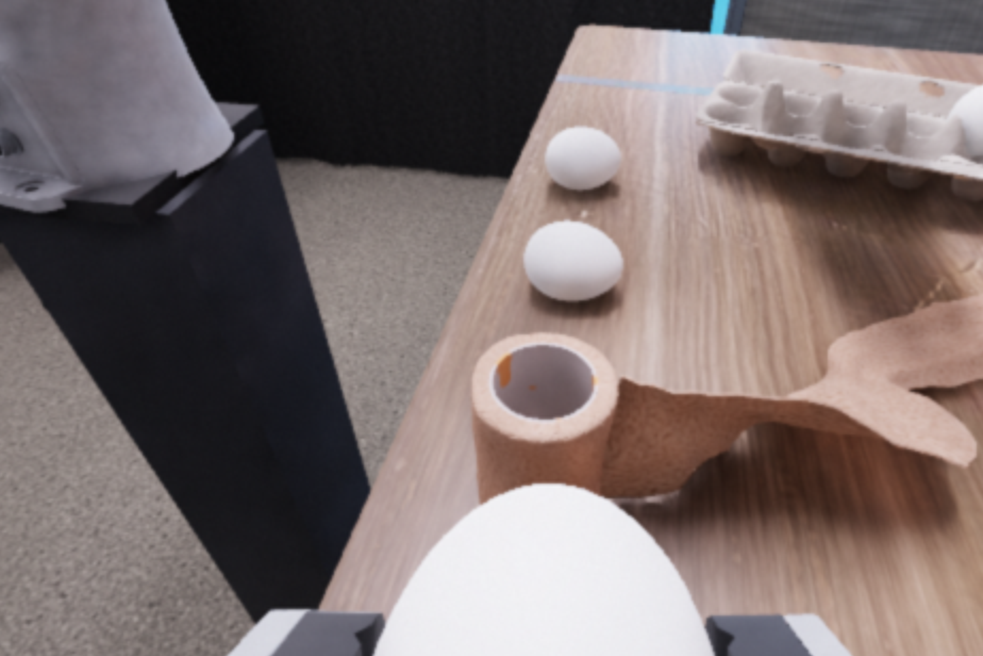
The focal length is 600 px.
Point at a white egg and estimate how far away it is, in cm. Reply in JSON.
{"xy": [584, 273], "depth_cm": 32.1}
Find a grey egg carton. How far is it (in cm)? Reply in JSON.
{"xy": [764, 94], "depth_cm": 48.9}
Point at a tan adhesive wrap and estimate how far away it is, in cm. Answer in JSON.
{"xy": [543, 437], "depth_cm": 17.6}
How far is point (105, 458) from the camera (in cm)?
125.6
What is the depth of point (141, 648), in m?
0.982
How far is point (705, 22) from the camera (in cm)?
181.4
